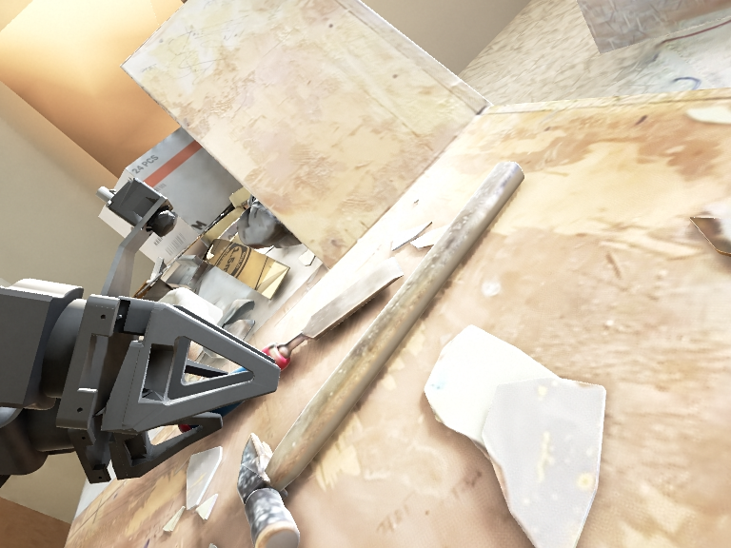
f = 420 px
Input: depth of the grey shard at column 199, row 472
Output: About 14 inches.
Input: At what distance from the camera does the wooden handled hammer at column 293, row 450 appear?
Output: Roughly 10 inches from the viewpoint.
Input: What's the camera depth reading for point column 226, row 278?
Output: Approximately 28 inches.
